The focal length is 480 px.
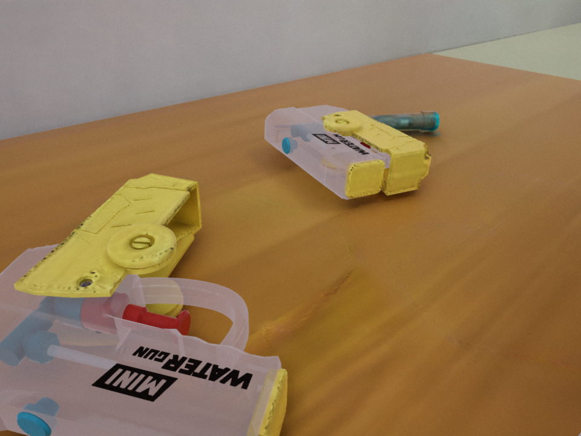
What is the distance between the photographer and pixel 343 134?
257mm

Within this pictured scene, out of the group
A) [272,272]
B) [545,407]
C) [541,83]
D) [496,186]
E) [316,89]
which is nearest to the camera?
[545,407]

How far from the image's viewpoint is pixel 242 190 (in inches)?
9.83

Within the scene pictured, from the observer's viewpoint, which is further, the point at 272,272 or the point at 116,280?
the point at 272,272

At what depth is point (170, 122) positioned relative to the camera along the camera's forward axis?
0.342 m

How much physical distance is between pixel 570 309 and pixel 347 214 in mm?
99

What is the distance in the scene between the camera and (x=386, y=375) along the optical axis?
0.474ft

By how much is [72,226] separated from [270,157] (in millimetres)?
123

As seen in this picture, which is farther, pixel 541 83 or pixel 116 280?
pixel 541 83

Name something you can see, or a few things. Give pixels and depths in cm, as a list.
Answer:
- yellow water gun (320, 144): 24.3 cm

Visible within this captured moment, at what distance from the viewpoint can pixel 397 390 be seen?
0.139 m

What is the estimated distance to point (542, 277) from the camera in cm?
19.3

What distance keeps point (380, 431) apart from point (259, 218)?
0.390ft

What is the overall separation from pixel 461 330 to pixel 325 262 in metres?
0.058

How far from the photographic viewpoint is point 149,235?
0.498 feet

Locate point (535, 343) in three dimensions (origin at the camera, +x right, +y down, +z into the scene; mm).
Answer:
(81, 41, 160)

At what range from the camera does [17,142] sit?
295mm

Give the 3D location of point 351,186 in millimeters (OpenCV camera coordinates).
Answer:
(29, -15, 228)
